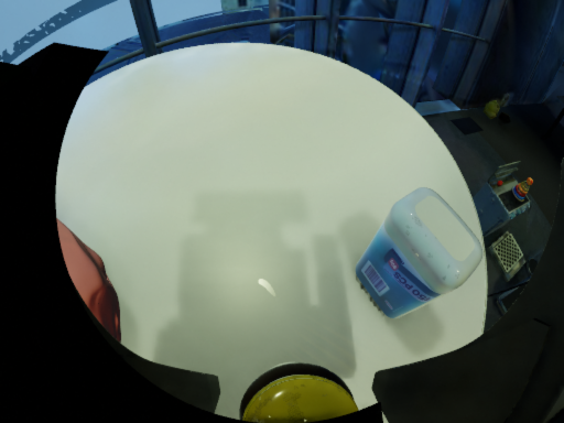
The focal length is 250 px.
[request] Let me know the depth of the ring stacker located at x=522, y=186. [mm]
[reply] 1034 millimeters
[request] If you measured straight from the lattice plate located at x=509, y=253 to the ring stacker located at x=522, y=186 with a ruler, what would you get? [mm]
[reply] 512 millimeters
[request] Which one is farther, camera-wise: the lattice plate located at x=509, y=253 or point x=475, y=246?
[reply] The lattice plate located at x=509, y=253
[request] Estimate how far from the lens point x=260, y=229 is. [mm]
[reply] 226 millimeters
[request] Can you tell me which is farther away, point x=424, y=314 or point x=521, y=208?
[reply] Point x=521, y=208
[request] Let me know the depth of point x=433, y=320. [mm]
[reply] 174 millimeters
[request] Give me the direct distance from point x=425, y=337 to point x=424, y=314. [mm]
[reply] 21 millimeters
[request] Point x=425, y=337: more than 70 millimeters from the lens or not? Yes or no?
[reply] Yes
